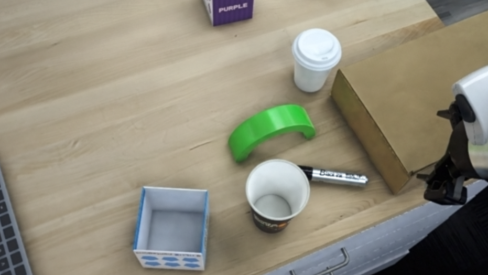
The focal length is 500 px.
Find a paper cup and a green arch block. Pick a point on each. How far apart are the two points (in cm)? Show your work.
Paper cup: pixel (274, 190), depth ≈ 78.1 cm
Green arch block: pixel (240, 137), depth ≈ 79.9 cm
Difference across the image ≈ 9.8 cm
Depth difference = 79.9 - 78.1 = 1.8 cm
Total distance = √(difference across the image² + depth difference²) = √(9.8² + 1.8²) = 10.0 cm
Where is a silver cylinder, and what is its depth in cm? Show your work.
Position in the image: (338, 177)
Edge pixels: (312, 174), (367, 181)
Apparent size = √((367 - 312)² + (181 - 174)²) = 55 px
Physical size ≈ 8.8 cm
Depth = focal length × physical size / apparent size = 500 × 8.8 / 55 = 80.0 cm
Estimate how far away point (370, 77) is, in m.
0.817
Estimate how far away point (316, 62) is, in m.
0.808
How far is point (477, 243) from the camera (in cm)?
170.2
